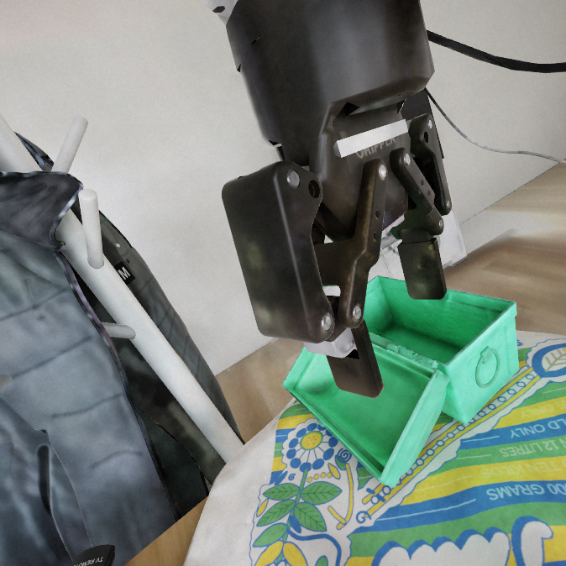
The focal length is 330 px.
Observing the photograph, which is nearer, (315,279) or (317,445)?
(315,279)

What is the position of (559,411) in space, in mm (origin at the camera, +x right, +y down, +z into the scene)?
(179, 83, 219)

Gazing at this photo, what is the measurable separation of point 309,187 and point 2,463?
491 mm

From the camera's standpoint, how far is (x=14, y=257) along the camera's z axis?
0.333 metres

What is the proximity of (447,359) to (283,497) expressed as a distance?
176mm

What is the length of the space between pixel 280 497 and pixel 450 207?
235mm

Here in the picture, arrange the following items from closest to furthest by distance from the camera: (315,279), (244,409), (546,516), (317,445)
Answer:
1. (315,279)
2. (546,516)
3. (317,445)
4. (244,409)

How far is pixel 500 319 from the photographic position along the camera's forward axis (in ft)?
0.746

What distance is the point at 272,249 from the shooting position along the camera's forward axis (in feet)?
0.343

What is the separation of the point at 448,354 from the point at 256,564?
0.217 m

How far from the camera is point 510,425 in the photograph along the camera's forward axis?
225 millimetres

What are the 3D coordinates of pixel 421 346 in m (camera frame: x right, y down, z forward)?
(0.133, 0.060, 0.319)

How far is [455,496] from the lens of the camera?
203 millimetres

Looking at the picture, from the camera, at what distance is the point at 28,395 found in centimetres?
32.2

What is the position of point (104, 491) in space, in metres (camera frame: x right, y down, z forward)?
(-0.199, 0.232, 0.369)

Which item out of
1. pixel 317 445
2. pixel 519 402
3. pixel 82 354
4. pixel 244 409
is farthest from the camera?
pixel 244 409

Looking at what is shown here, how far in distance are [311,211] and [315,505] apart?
0.220m

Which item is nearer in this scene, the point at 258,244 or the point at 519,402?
the point at 258,244

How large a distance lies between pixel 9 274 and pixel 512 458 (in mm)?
444

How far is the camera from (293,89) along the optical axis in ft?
0.375

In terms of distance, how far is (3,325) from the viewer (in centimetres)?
31.0

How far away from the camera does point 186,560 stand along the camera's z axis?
231mm
